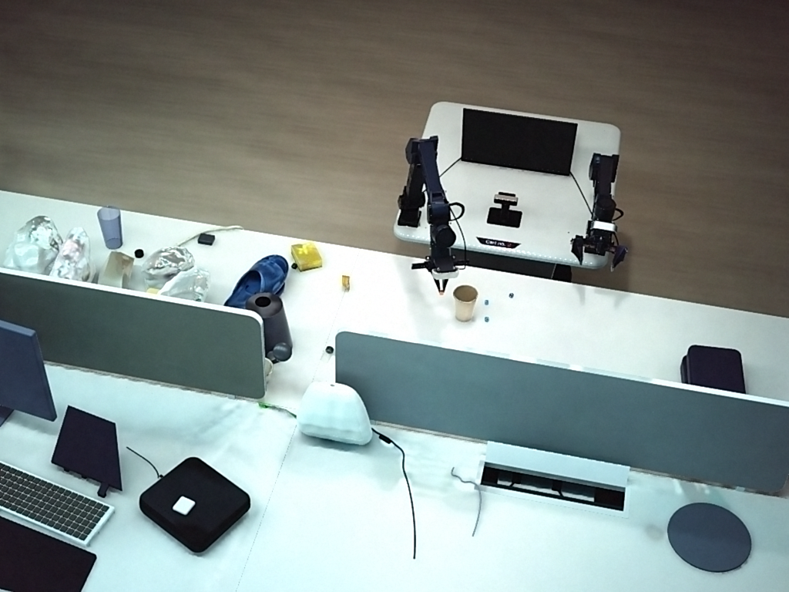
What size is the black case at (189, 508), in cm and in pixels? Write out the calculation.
Real size ≈ 20.5 cm
Opposite edges: (169, 534), (218, 471)
Apparent size = √((218 - 169)² + (534 - 471)²) = 80 px
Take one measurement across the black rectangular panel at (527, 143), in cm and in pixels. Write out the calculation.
Real size ≈ 37.9 cm
Opposite edges: (462, 134), (573, 150)
Apparent size = √((573 - 462)² + (150 - 134)²) = 112 px
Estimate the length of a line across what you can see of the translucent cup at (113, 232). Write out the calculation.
Real size ≈ 14.1 cm
Opposite edges: (106, 205), (117, 248)
Apparent size = √((117 - 106)² + (248 - 205)²) = 44 px
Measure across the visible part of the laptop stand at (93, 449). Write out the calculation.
Real size ≈ 17.2 cm
Opposite edges: (83, 478), (105, 419)
Apparent size = √((105 - 83)² + (478 - 419)²) = 63 px
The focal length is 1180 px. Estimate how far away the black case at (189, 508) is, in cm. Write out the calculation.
Distance from the camera = focal length · real size / apparent size = 1180 · 20.5 / 80 = 302.4 cm
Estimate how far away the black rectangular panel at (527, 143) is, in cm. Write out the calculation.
Distance from the camera = focal length · real size / apparent size = 1180 · 37.9 / 112 = 399.3 cm
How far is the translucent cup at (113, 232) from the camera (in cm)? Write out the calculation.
Distance from the camera = focal length · real size / apparent size = 1180 · 14.1 / 44 = 378.1 cm
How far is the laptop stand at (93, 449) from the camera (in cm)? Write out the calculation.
Distance from the camera = focal length · real size / apparent size = 1180 · 17.2 / 63 = 322.2 cm
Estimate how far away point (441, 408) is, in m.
3.138
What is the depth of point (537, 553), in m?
2.951
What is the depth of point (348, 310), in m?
3.572
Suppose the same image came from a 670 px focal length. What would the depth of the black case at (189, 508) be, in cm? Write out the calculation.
Distance from the camera = focal length · real size / apparent size = 670 · 20.5 / 80 = 171.7 cm
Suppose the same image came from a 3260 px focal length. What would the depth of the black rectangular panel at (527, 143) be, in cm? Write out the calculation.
Distance from the camera = focal length · real size / apparent size = 3260 · 37.9 / 112 = 1103.2 cm
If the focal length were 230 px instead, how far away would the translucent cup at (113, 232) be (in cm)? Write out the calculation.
Distance from the camera = focal length · real size / apparent size = 230 · 14.1 / 44 = 73.7 cm
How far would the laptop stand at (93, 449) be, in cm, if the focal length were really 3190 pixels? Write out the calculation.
Distance from the camera = focal length · real size / apparent size = 3190 · 17.2 / 63 = 870.9 cm
